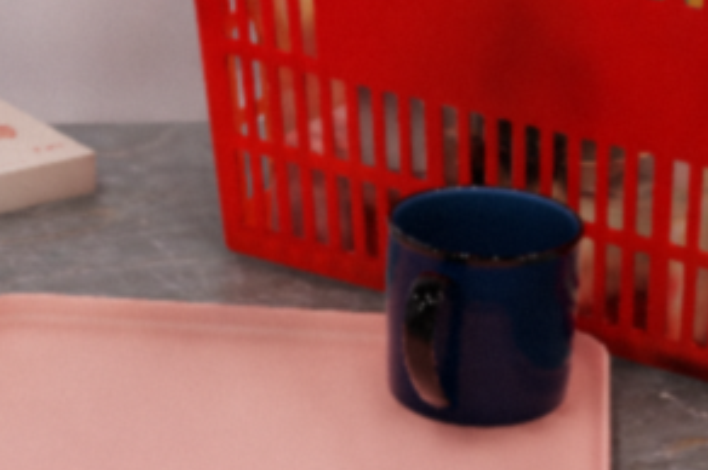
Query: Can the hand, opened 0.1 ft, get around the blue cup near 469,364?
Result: no
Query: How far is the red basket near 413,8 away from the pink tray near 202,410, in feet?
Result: 0.7 ft
